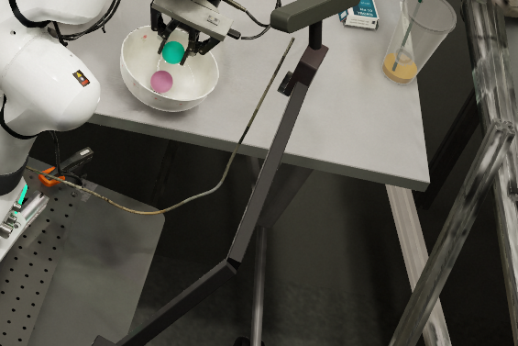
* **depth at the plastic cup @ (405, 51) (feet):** 14
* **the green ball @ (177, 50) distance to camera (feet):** 13
